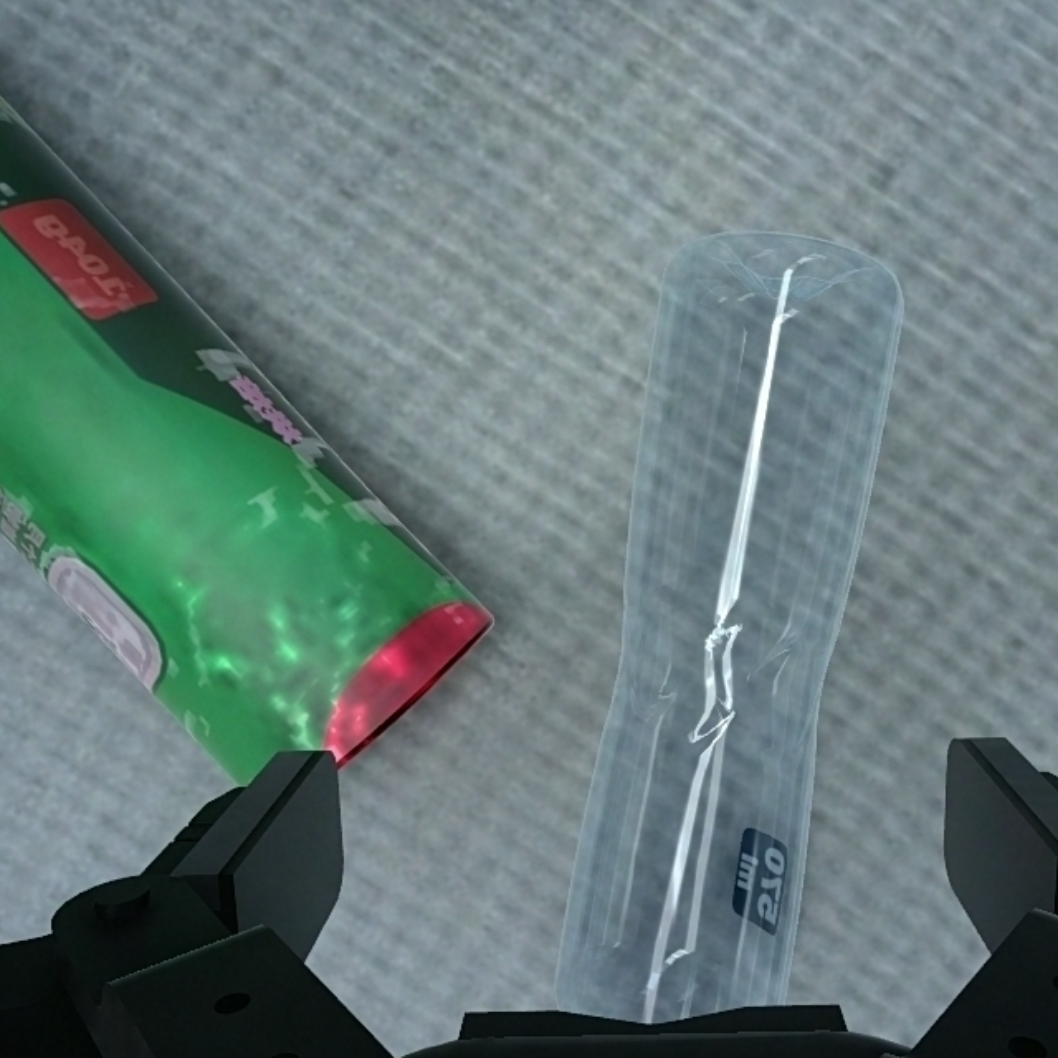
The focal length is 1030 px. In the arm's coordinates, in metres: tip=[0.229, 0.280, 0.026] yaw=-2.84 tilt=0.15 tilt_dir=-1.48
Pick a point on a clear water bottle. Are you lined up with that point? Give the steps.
Clear water bottle: at (787, 333)
Spot straight below the gripper: (627, 683)
Offset right in the image ≈ 0.035 m
Offset up in the image ≈ 0.078 m
Image right, in the arm's axes = (cos(yaw), sin(yaw)) = (cos(-2.84), sin(-2.84)) = (-0.955, -0.297)
Image up, in the arm's axes = (-sin(yaw), cos(yaw)) = (0.297, -0.955)
Move = offset right × image right + offset up × image up = 0.035 × (-0.955, -0.297) + 0.078 × (0.297, -0.955) = (-0.010, -0.085) m
Target = tip + move = (0.229, 0.280) + (-0.010, -0.085) = (0.219, 0.195) m
Distance to move = √((-0.010)² + (-0.085)²) = 0.086 m
Lined up (within 0.02 m)? 0.086 ≥ 0.02, so no
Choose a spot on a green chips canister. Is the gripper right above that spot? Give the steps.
Green chips canister: at (207, 460)
Spot straight below the gripper: (627, 683)
Offset right in the image ≈ -0.087 m
Offset up in the image ≈ 0.052 m
Image right, in the arm's axes = (cos(yaw), sin(yaw)) = (cos(-2.84), sin(-2.84)) = (-0.955, -0.297)
Image up, in the arm's axes = (-sin(yaw), cos(yaw)) = (0.297, -0.955)
Move = offset right × image right + offset up × image up = -0.087 × (-0.955, -0.297) + 0.052 × (0.297, -0.955) = (0.099, -0.024) m
Target = tip + move = (0.229, 0.280) + (0.099, -0.024) = (0.328, 0.256) m
Distance to move = √(0.099² + (-0.024)²) = 0.102 m
Lined up (within 0.02 m)? 0.102 ≥ 0.02, so no
